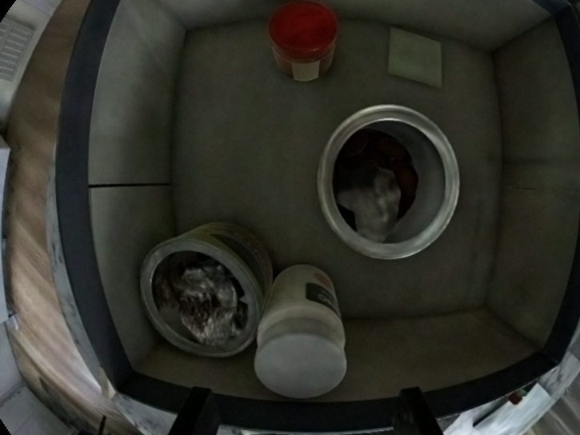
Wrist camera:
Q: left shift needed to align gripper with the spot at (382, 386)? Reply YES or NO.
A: NO
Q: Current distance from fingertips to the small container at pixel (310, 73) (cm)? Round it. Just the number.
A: 19
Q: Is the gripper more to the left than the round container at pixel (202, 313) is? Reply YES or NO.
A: NO
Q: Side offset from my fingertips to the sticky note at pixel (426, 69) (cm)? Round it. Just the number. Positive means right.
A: 10
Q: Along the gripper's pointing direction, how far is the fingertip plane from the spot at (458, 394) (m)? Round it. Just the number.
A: 0.02
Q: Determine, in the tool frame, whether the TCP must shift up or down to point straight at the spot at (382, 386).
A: down
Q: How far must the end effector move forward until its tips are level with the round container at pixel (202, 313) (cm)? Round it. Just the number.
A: 8
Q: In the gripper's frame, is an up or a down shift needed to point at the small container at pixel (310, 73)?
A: up
